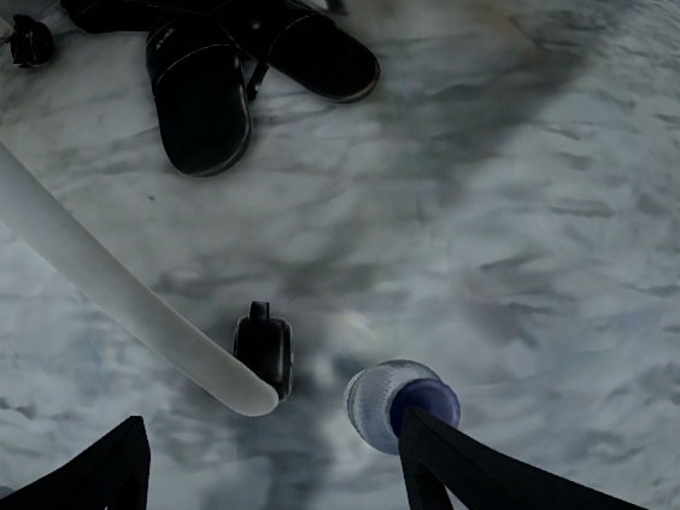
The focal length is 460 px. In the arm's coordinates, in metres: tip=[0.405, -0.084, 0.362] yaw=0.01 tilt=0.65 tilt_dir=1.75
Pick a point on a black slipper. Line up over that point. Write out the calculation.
Black slipper: pixel (198, 113)
Where the gripper would land: (310, 398)
Gap right in the picture ≈ -0.105 m
Gap up in the picture ≈ 0.303 m
Picture right, in the arm's axes = (cos(yaw), sin(yaw)) = (cos(0.01), sin(0.01)) = (1.000, 0.010)
Picture up, in the arm's axes = (-sin(yaw), cos(yaw)) = (-0.010, 1.000)
Move = gap right × picture right + gap up × picture up = -0.105 × (1.000, 0.010) + 0.303 × (-0.010, 1.000) = (-0.108, 0.302) m
Goal = tip + move = (0.405, -0.084) + (-0.108, 0.302) = (0.297, 0.218) m
Length of the move = √((-0.108)² + 0.302²) = 0.321 m
Lined up before moving (within 0.02 m)? 0.321 ≥ 0.02, so no
